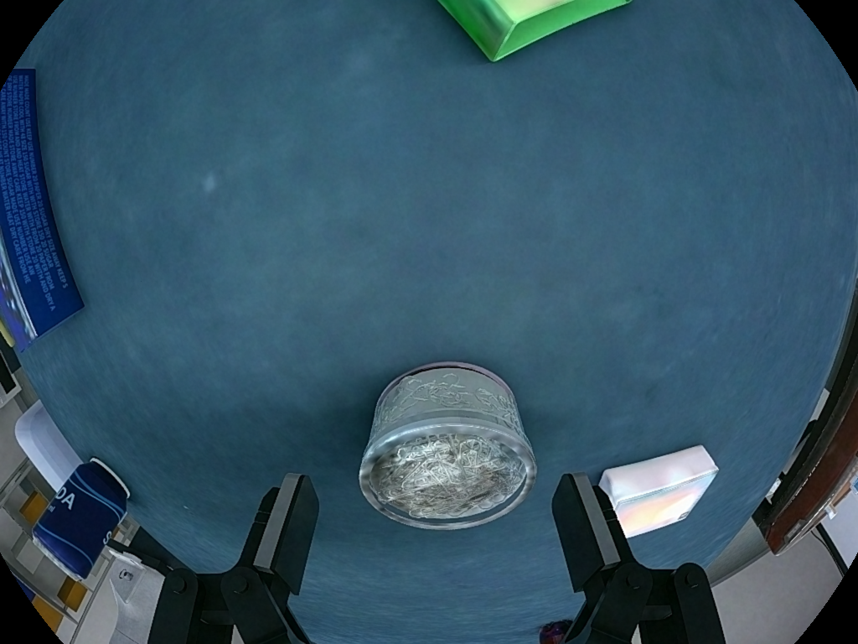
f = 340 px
the white small box located at column 675, row 484 offset left or right of the gripper (inches; count right as positive): 5.1
pixel column 102, row 416 offset left or right of the gripper (inches; use signs: + is right): -9.4
pixel column 615, row 139 offset left or right of the gripper (inches; count right as positive): 2.3
pixel column 321, row 506 offset left or right of the gripper (inches; count right as positive): -2.6
fingertip plane to the white small box located at column 675, row 484 (inches): 0.3
